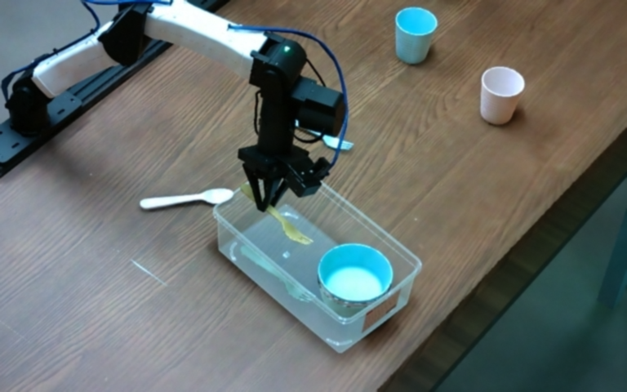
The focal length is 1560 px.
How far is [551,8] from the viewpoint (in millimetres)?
3059

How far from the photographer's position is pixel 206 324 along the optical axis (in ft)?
8.101

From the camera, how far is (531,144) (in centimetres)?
279.9

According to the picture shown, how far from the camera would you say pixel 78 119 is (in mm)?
2755

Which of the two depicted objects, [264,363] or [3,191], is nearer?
[264,363]

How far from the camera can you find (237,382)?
7.867 ft

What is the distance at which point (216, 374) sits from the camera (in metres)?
2.405

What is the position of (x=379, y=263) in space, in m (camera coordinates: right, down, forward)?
(0.106, 0.109, 2.513)

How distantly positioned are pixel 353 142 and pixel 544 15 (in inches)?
20.97

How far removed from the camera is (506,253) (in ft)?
8.588

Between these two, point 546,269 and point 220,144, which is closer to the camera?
point 220,144

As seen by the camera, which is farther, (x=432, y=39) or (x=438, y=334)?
(x=432, y=39)

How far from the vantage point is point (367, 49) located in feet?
9.637

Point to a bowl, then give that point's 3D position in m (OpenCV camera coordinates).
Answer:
(349,267), at (0.058, 0.116, 2.537)

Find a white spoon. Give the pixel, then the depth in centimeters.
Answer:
(217,198), 265.0 centimeters

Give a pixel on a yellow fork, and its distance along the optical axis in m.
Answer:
[292, 233], 2.453 m

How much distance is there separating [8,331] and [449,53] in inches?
40.00

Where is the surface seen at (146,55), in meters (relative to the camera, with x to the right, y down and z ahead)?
(-0.305, -0.258, 2.852)

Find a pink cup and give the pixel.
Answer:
(494,102)

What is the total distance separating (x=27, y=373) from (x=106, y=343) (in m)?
0.131

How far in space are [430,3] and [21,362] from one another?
112.9 centimetres
